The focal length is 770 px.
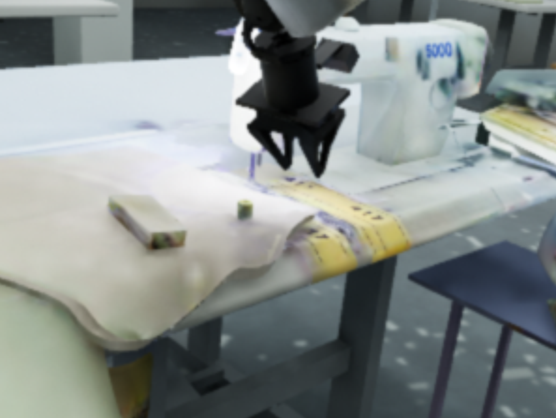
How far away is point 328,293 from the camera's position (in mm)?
2524

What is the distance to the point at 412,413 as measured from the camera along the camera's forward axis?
193.9 centimetres

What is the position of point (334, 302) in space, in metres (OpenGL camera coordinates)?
(0.183, -0.304, -2.466)

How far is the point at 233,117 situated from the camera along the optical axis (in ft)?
3.689

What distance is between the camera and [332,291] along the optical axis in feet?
8.330

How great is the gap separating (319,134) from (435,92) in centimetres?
55.2

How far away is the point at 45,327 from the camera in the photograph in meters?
0.734

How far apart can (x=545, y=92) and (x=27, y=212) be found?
1.069 meters

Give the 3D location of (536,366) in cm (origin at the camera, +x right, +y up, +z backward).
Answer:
(76.1, -46.3, -220.4)

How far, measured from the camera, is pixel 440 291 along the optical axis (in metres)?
1.479

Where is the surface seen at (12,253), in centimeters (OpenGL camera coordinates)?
(-28.2, -4.8, -82.7)

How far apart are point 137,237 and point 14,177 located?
270 millimetres

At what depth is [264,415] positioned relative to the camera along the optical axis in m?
1.882

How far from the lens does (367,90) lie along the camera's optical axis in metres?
1.303

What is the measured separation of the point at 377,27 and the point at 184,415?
0.734m

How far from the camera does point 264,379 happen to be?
4.761 feet
